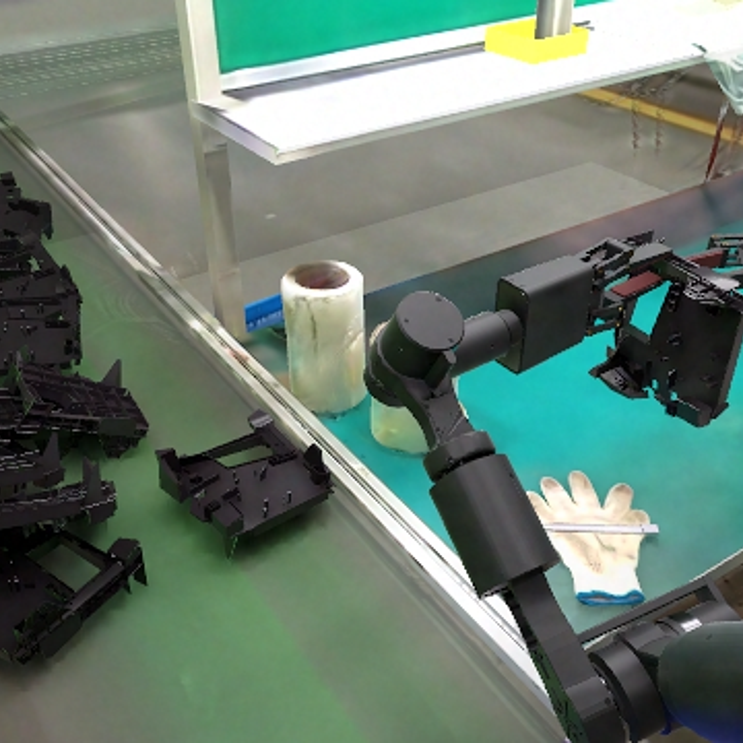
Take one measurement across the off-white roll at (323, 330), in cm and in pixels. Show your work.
Real size ≈ 22.1 cm
Endpoints: (321, 260), (326, 412)
Size in the image = √((326 − 321)² + (412 − 260)²) = 152 px
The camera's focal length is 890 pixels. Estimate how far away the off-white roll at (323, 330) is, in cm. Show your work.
Distance from the camera = focal length × real size / size in the image = 890 × 22.1 / 152 = 129.4 cm
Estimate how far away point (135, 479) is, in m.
1.158
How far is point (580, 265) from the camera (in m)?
0.882
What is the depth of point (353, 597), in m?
0.985
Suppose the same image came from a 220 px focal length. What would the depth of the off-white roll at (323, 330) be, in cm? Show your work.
Distance from the camera = focal length × real size / size in the image = 220 × 22.1 / 152 = 32.0 cm
